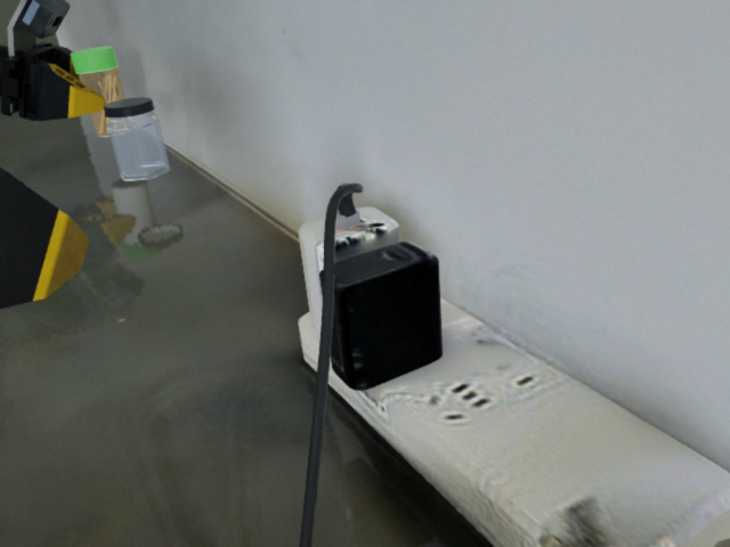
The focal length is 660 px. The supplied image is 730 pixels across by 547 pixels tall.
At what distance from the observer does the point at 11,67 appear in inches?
27.32

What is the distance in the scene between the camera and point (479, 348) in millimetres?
311

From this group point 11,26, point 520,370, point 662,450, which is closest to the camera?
point 662,450

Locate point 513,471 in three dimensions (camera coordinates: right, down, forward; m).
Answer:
(0.054, 0.072, 0.239)

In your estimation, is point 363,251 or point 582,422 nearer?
point 582,422

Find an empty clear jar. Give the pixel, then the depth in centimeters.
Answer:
(140, 156), 68.0 centimeters

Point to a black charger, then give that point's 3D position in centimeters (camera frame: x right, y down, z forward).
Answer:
(402,292), at (1.6, 0.8, 27.7)

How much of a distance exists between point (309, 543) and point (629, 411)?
0.14 m

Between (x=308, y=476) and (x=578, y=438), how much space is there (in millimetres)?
106

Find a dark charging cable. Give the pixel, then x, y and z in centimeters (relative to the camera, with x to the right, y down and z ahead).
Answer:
(325, 343), at (-1.4, 2.5, 23.2)

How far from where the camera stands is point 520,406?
27.1 centimetres

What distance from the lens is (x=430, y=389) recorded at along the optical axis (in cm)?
28.7

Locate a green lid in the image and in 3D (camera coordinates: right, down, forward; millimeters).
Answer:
(89, 56), at (-297, -234, 710)

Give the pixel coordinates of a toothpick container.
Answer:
[106,81]

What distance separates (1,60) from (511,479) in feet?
2.37

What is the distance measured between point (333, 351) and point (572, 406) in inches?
4.06

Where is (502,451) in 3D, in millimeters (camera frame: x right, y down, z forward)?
(52, 67, 249)

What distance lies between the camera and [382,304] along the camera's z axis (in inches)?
10.79

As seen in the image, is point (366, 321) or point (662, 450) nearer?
point (662, 450)

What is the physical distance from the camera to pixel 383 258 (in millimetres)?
286

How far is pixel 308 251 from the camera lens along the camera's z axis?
1.027 ft

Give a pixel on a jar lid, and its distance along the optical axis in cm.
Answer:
(123,111), 66.0 cm

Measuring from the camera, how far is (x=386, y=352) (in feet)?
0.93
